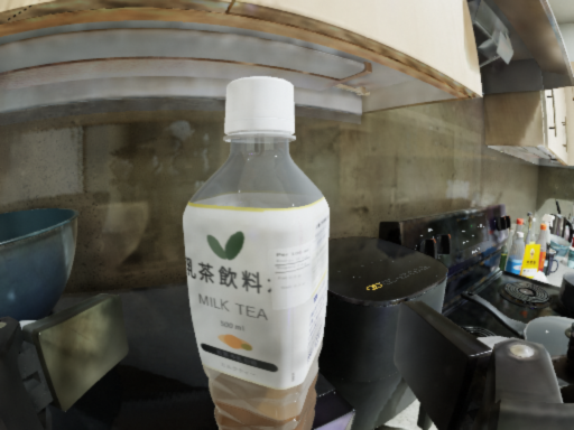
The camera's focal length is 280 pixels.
Question: Point <39, 281>: still ahead of the fingertips after they advance 200 mm in the direction they face?
Answer: no

Question: what sideways move puts the gripper in line with the tea bottle at <251, 227>? (Unit: millimetres)
Answer: I need to move sideways to line up with the tea bottle at <251, 227>, and the move is 2 mm to the left.

Question: how far is point <241, 224> in front of gripper along the direction its pointing
(Unit: millimetres)
Answer: Along the gripper's pointing direction, point <241, 224> lies ahead of the fingertips by 8 mm.

Question: how far is the hand from point <243, 259> at the finger tips
(Unit: millimetres)
Answer: The straight-line distance between the gripper tips and point <243, 259> is 23 mm.

Question: left or right for point <39, 281>
Answer: To reach point <39, 281>, the hand has to go left.

Question: find the forward offset of the tea bottle at <251, 227> from the fingertips along the tool axis
(Unit: millimetres)
Answer: Projected onto the approach axis, the distance from the fingertips to the tea bottle at <251, 227> comes to 7 mm.

Question: wrist view, fingers at the tea bottle at <251, 227>, up or down?
Answer: Per the wrist feed, pointing the jaws at the tea bottle at <251, 227> needs a move up.

